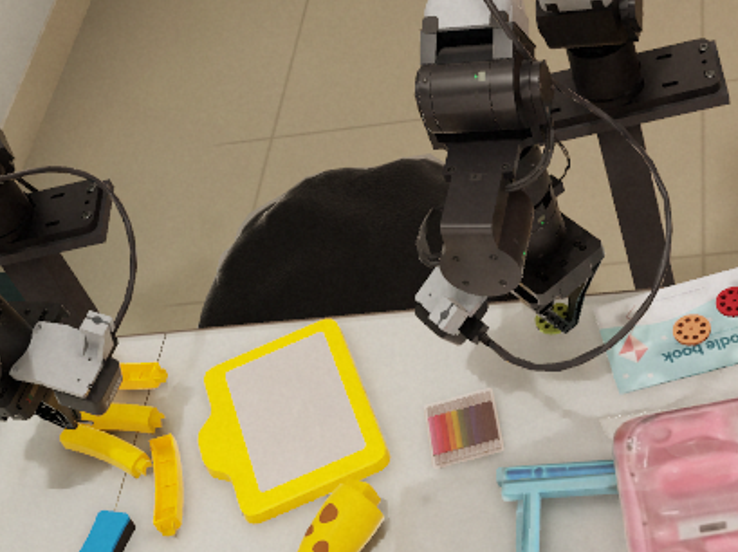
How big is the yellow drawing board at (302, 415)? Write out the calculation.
True size ≈ 14.7 cm
Edge pixels: (202, 459), (365, 389)
Size in pixels = sqrt((365 - 202)^2 + (459 - 389)^2) = 177 px
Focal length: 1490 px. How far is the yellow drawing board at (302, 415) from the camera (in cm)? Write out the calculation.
Depth = focal length * true size / size in pixels = 1490 * 14.7 / 177 = 123.7 cm
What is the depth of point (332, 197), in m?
1.72
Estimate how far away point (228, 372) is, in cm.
129.0
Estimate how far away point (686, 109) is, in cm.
137.0
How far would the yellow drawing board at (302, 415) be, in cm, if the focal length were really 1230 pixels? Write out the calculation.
Depth = focal length * true size / size in pixels = 1230 * 14.7 / 177 = 102.2 cm
